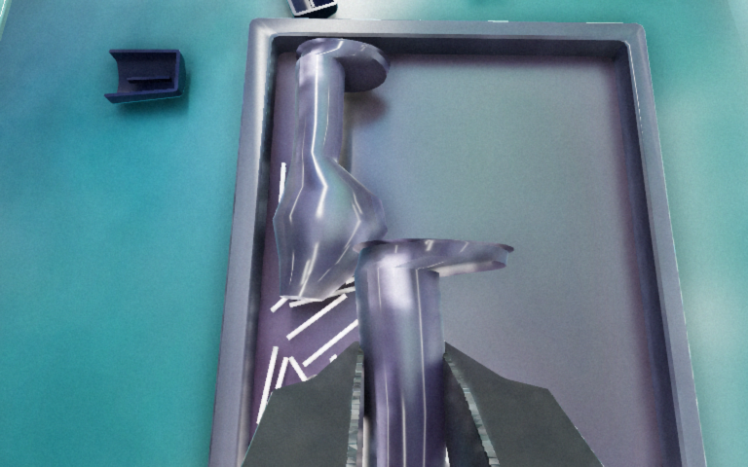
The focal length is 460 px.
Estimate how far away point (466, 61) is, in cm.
18.9
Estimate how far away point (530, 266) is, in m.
0.168
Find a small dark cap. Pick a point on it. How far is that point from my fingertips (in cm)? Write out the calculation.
Where the fingertips would meet: at (398, 349), depth ≈ 10.5 cm
Small dark cap: at (143, 78), depth ≈ 18.4 cm
Forward = object depth − fingertip depth = 18.4 − 10.5 = 7.9 cm
Right of the fingertips ≈ -9.7 cm
Down from the fingertips ≈ -8.8 cm
Straight-line distance = √(forward² + right² + down²) = √(7.9² + (-9.7)² + (-8.8)²) = 15.3 cm
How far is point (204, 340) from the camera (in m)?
0.164
